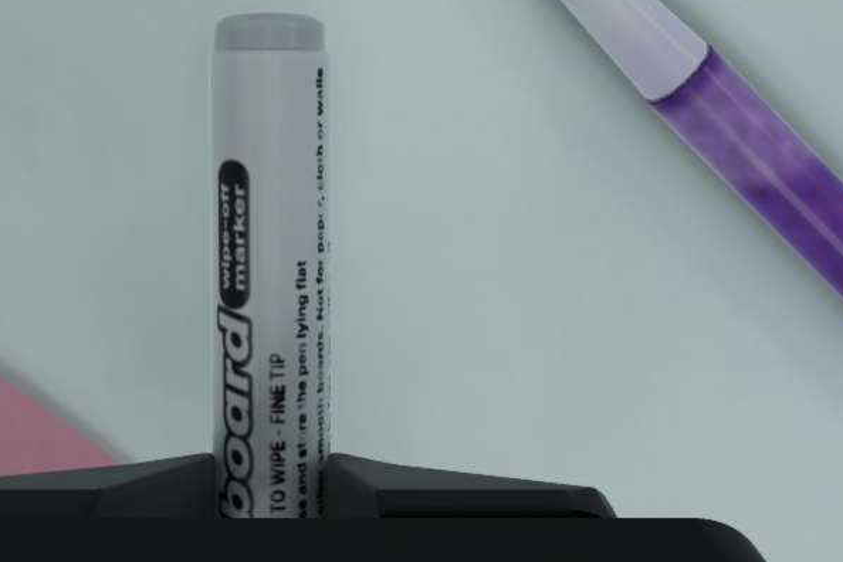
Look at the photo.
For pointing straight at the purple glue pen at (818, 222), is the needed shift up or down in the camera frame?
up

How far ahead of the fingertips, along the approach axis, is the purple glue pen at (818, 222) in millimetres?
around 58 millimeters

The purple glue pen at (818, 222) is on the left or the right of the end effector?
right

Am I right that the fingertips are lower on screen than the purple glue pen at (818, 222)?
yes

